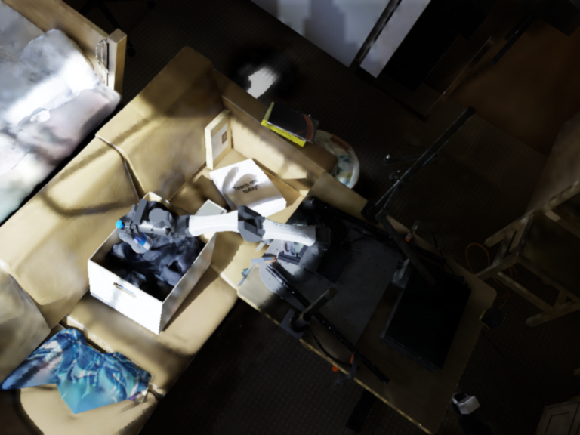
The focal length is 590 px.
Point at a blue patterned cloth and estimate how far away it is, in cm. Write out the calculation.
Location: (94, 370)
Endpoints: (26, 358), (147, 390)
Size in the image = √((147 - 26)² + (390 - 358)²) = 125 px
Actual size ≈ 45.2 cm
Depth = focal length · actual size / size in the image = 590 · 45.2 / 125 = 213.3 cm
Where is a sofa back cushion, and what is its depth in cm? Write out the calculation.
Location: (40, 255)
Endpoints: (18, 284), (131, 178)
Size in the image = √((131 - 18)² + (284 - 178)²) = 155 px
Actual size ≈ 56.0 cm
Depth = focal length · actual size / size in the image = 590 · 56.0 / 155 = 213.2 cm
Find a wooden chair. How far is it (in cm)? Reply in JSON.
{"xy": [532, 252], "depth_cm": 285.4}
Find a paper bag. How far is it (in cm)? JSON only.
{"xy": [264, 200], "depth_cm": 257.6}
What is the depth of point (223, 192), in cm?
259.0
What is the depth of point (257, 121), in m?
2.569
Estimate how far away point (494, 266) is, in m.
3.027
